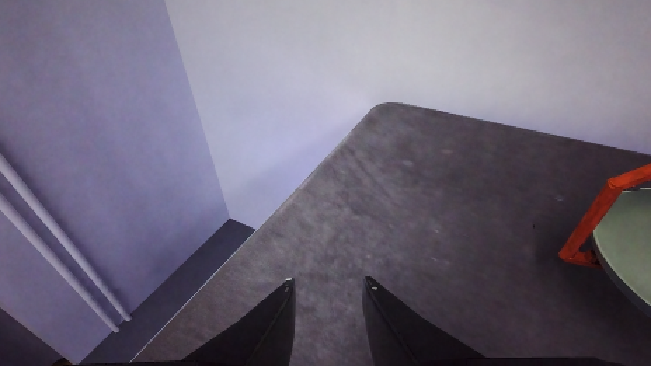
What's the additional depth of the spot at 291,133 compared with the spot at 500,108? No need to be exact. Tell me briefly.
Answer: It's 0.34 meters deeper.
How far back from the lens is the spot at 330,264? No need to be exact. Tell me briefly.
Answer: Roughly 0.44 meters from the viewpoint.
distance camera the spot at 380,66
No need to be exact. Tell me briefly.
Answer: 0.76 meters or so.
